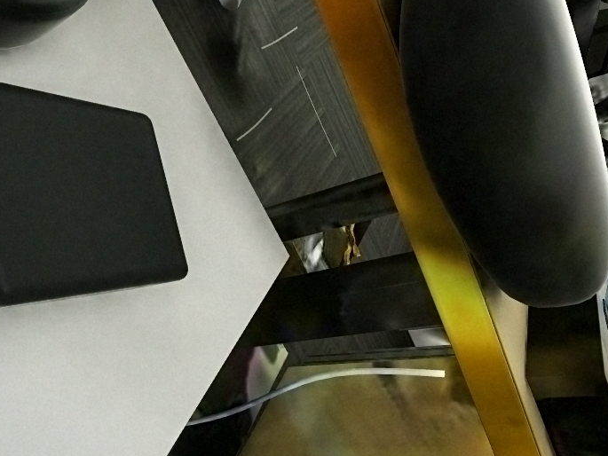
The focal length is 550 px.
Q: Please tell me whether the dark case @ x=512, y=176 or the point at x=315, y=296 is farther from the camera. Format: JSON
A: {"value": "point at x=315, y=296"}
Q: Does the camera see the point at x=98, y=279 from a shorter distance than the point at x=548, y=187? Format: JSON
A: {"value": true}
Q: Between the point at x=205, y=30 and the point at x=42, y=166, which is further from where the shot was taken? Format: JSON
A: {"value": "point at x=205, y=30"}
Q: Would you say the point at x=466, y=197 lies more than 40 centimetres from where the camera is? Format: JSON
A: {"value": false}
